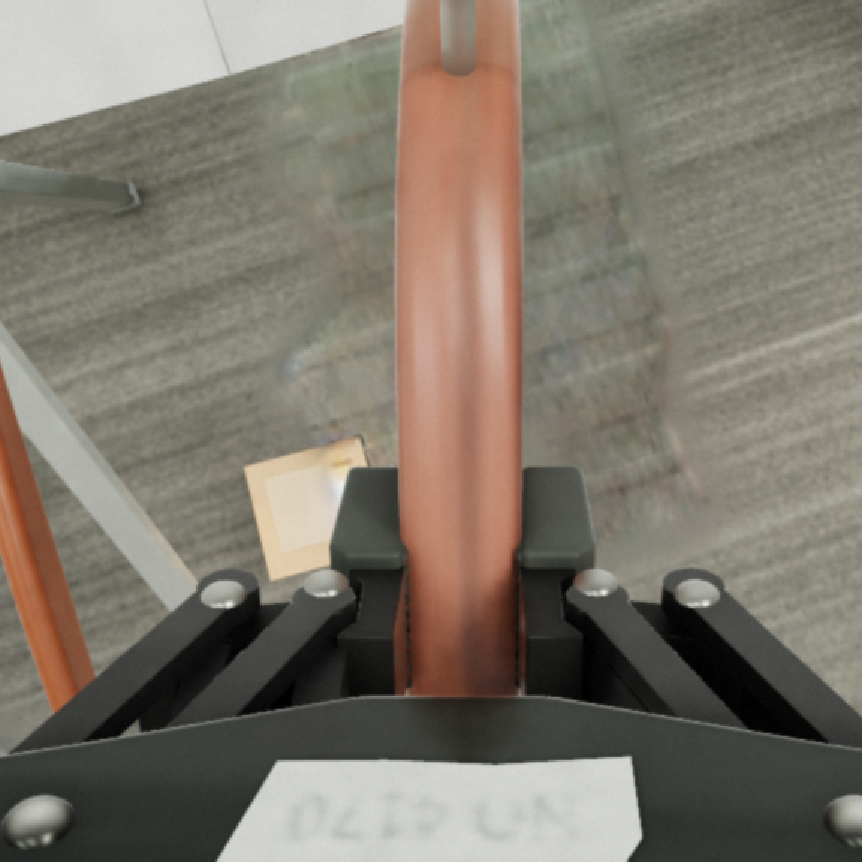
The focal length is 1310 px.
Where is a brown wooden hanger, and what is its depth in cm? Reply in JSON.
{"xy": [466, 89], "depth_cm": 13.4}
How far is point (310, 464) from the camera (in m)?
1.369
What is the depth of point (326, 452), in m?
1.372
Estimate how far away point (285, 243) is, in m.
1.435
